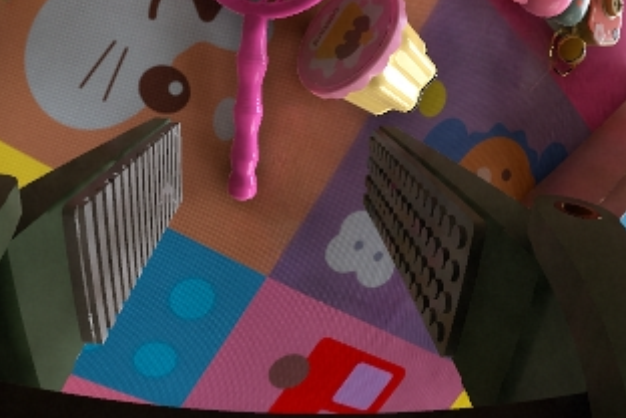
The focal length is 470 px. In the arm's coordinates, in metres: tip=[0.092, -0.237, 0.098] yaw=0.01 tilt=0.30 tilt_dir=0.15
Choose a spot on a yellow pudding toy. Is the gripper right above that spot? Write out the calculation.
Yellow pudding toy: at (370, 43)
Spot straight below the gripper: (213, 120)
Gap right in the image: about 0.052 m
Gap up in the image: about 0.036 m
Image right, in the arm's axes = (cos(yaw), sin(yaw)) = (cos(0.01), sin(0.01)) = (1.000, 0.010)
Image up, in the arm's axes = (-sin(yaw), cos(yaw)) = (-0.010, 1.000)
Move = gap right * image right + gap up * image up = 0.052 * (1.000, 0.010) + 0.036 * (-0.010, 1.000) = (0.052, 0.037) m
New position = tip + move = (0.092, -0.237) + (0.052, 0.037) = (0.144, -0.200) m
Distance to move = sqrt(0.052^2 + 0.037^2) = 0.064 m
Lined up (within 0.02 m)? 0.064 >= 0.02, so no
